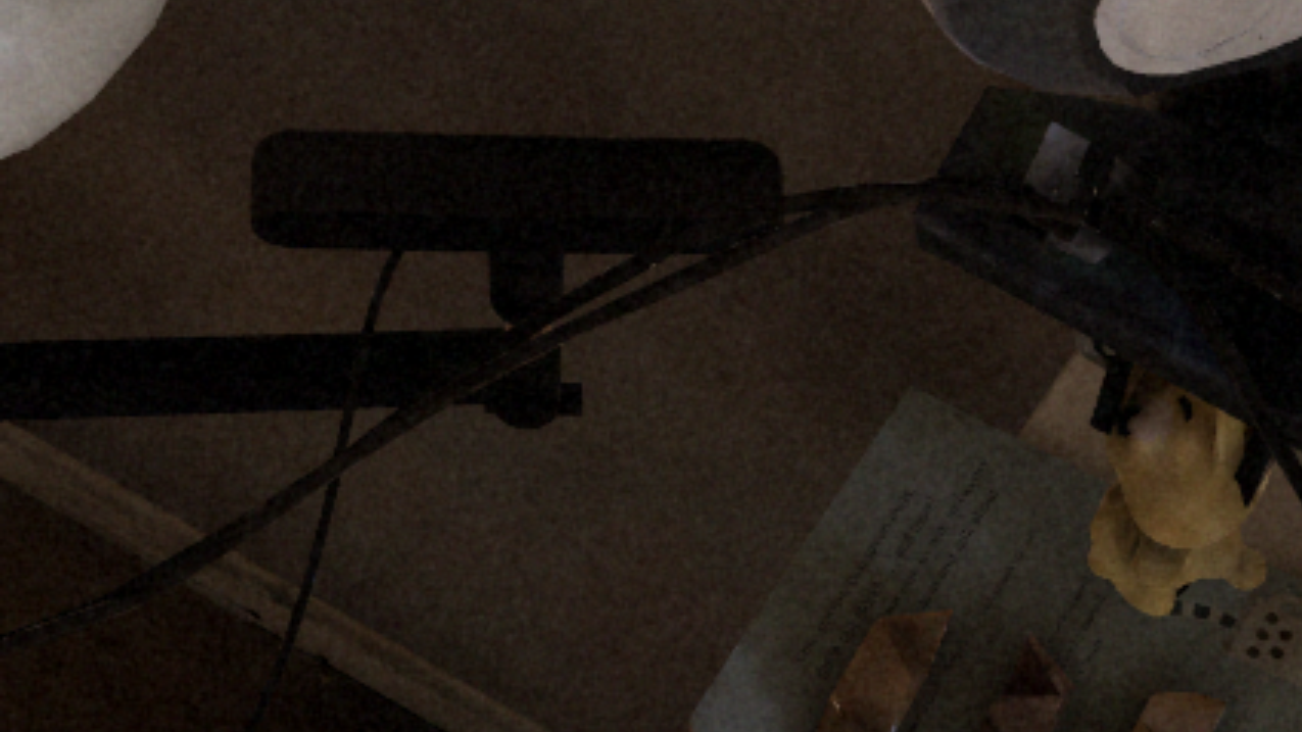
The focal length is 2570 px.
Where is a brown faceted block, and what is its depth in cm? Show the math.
Position in the image: (899, 650)
Endpoints: (845, 668), (909, 704)
Size in pixels = √((909 - 845)² + (704 - 668)²) = 73 px
Actual size ≈ 2.5 cm
Depth = focal length × actual size / size in pixels = 2570 × 2.5 / 73 = 88.0 cm
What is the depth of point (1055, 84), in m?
0.491
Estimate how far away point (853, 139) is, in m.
1.244
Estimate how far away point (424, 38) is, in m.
1.355
